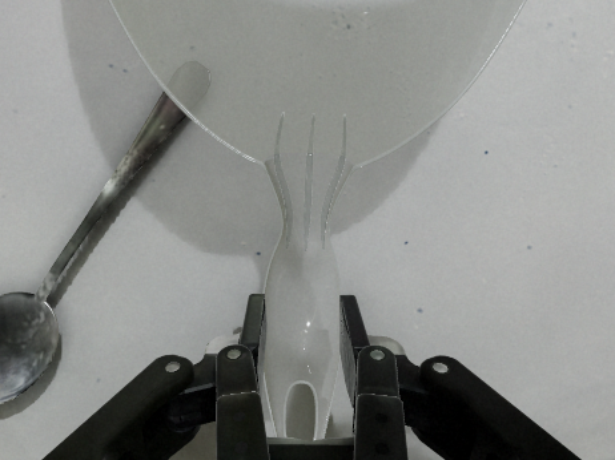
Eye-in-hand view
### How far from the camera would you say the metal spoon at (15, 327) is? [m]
0.176

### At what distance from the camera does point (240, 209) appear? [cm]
18.6

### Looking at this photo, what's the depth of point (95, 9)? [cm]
18.1

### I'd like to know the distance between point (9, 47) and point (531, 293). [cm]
27.1

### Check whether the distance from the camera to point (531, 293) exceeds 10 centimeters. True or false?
True

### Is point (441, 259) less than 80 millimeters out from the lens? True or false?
False

